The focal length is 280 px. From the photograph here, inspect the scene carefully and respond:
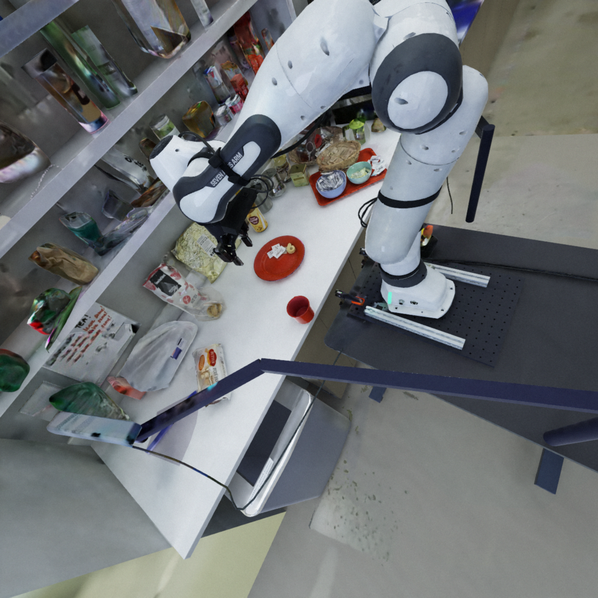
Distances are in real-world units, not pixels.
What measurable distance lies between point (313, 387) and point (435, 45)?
5.922ft

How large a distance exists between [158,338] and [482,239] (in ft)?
4.254

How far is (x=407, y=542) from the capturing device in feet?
4.416

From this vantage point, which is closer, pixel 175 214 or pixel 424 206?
pixel 424 206

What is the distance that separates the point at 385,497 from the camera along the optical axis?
145.8 centimetres

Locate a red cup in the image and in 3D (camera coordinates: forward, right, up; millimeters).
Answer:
[307,313], at (1038, 30, -55)

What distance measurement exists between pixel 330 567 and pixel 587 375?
1.466 m

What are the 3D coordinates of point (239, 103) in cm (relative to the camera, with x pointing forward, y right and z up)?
(108.8, -23.2, 76.1)

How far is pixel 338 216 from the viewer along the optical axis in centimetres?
131.4

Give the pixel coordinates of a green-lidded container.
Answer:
(358,135)

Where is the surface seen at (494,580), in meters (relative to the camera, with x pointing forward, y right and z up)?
(1.190, 0.830, -1.200)

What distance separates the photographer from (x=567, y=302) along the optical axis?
0.788 metres

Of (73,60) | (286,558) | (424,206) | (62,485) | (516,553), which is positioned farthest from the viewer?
(286,558)

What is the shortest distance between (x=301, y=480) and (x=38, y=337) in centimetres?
111.1

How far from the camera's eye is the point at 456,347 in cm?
81.4

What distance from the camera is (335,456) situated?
5.119 feet

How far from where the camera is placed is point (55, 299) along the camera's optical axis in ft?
2.558

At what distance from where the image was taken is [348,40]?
33.9 centimetres

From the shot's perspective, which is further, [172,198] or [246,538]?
[246,538]

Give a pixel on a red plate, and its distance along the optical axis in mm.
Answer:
(283,269), 1272 mm
